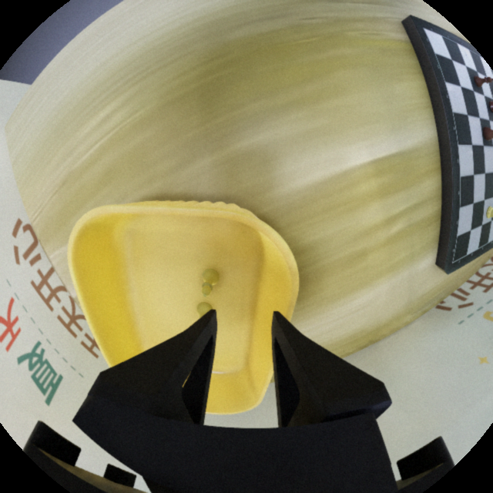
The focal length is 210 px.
sideways move to the point at (277, 113) ... Right by 25 millimeters.
lens-to-point at (350, 209) distance ... 173 millimeters.
fingertip plane to the point at (277, 113) ... 84 millimeters.
fingertip-to-point at (137, 91) distance ... 204 millimeters.
gripper centering move for the point at (350, 209) ... Right by 95 millimeters and up by 48 millimeters.
